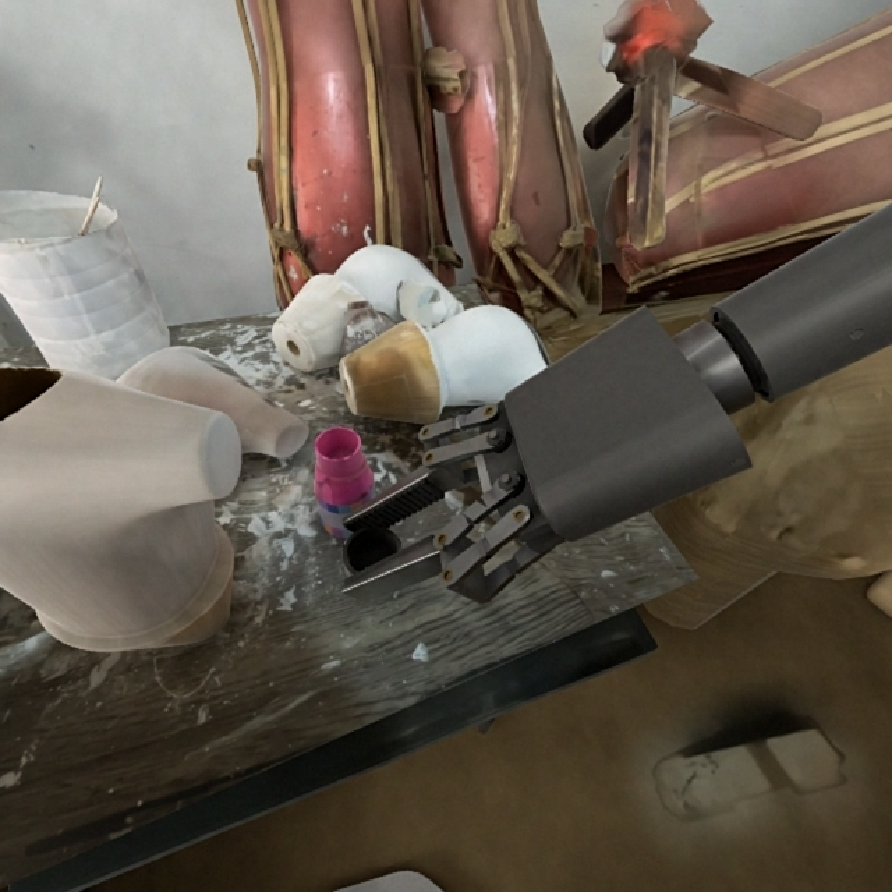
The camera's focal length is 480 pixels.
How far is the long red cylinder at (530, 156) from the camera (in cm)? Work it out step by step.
Real span ~ 16.7 cm
Edge pixels: (452, 175), (576, 146)
Apparent span = sqrt((576 - 452)**2 + (175 - 146)**2) = 127 px
Depth = focal length * real span / apparent span = 480 * 16.7 / 127 = 63.1 cm
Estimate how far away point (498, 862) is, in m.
0.795
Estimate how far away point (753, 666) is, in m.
1.031
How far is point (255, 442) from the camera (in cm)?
35.0
